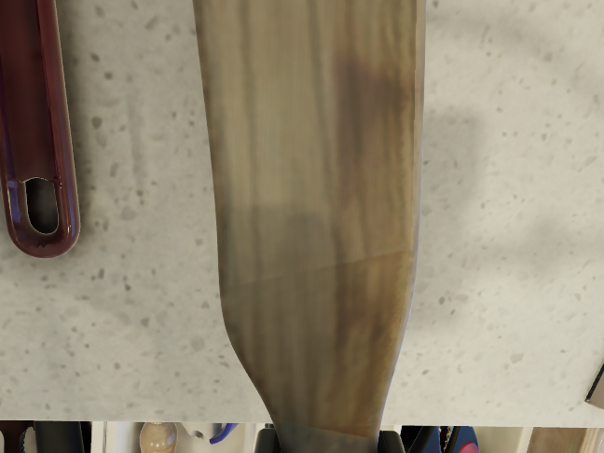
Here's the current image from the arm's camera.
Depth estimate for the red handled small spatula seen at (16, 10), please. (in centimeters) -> ~12.9 centimeters
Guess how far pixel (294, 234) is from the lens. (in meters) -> ~0.093 meters
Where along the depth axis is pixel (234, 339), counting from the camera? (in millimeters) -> ~100 millimeters
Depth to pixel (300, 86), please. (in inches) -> ~3.3 inches
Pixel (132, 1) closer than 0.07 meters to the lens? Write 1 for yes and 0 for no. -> 0
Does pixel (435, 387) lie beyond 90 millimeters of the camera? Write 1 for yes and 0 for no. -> 1
